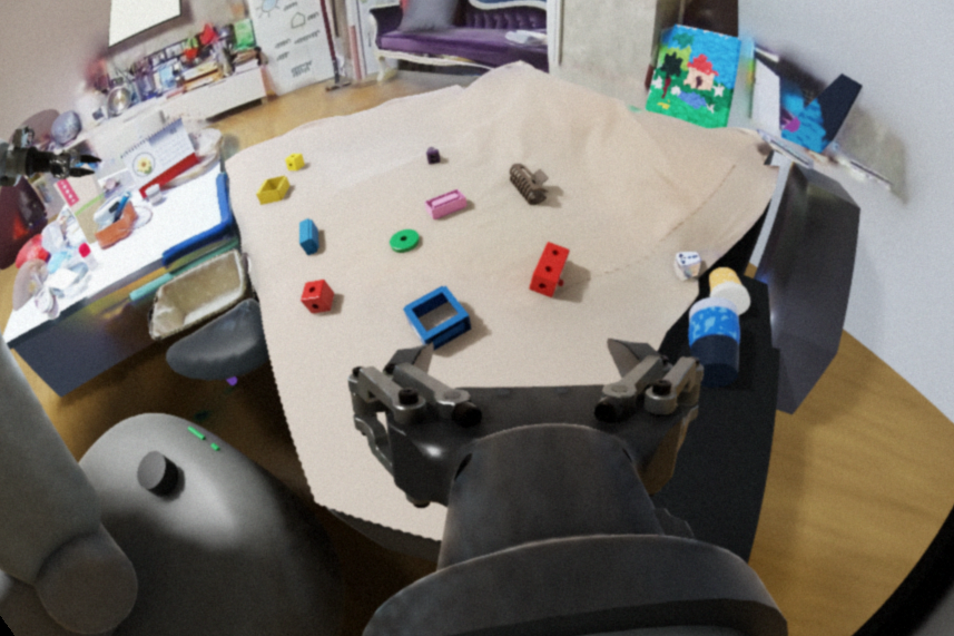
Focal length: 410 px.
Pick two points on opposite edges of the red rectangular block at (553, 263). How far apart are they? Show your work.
Real size ≈ 7.6 cm
Edge pixels: (542, 295), (560, 246)
Size in the image = √((560 - 542)² + (295 - 246)²) = 52 px
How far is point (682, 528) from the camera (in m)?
0.062
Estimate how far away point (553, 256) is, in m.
0.571
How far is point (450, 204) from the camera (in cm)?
67.7
